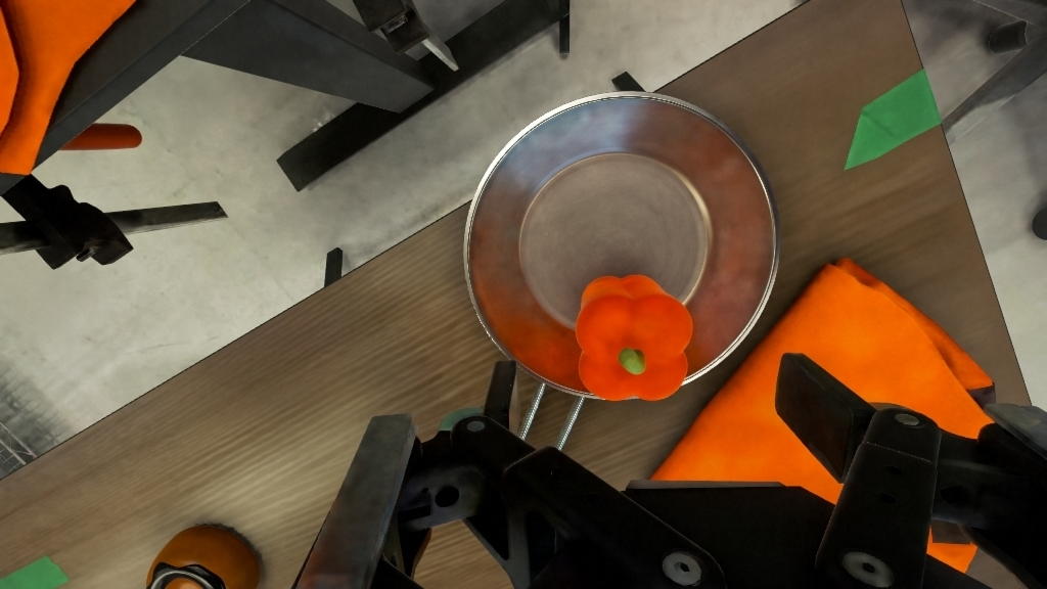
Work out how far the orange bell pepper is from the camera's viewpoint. It's about 17.3 cm away.
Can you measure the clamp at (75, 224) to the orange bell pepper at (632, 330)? approx 36.2 cm
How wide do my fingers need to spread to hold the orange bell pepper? That'd be about 4.3 cm.
